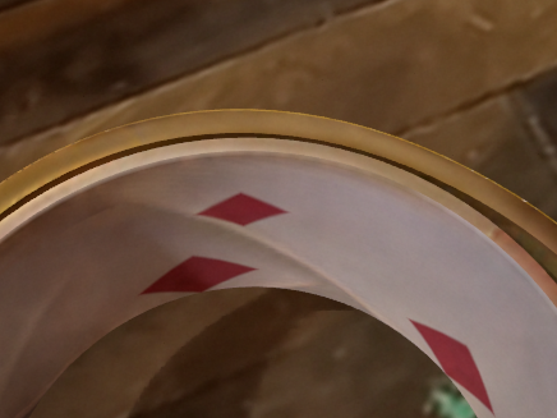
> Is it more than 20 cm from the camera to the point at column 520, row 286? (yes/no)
no
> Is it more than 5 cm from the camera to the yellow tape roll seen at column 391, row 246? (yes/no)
yes
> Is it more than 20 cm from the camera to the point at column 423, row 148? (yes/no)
no
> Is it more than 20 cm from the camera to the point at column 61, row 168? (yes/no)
no
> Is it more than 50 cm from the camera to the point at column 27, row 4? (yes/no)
no
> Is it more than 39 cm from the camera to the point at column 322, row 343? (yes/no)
no
